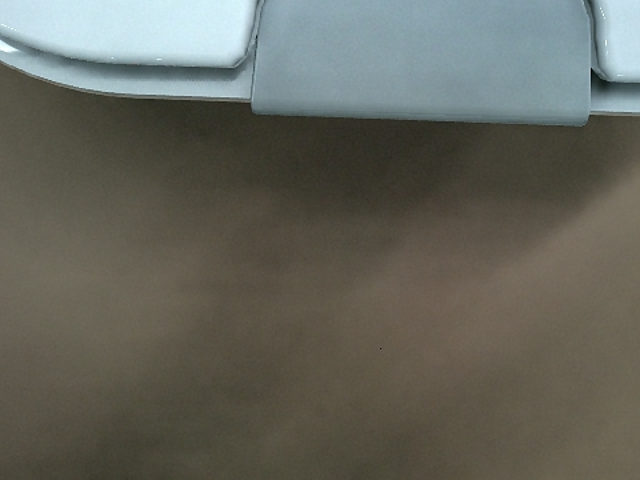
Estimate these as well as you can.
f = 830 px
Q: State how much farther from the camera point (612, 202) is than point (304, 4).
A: Approximately 16.7 cm.
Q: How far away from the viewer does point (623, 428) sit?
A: Approximately 34.6 cm.
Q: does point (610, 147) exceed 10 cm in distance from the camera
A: Yes.
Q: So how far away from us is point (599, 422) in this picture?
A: Approximately 34.6 cm.
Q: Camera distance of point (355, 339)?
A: Approximately 34.1 cm.
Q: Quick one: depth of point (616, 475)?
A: Approximately 35.3 cm.
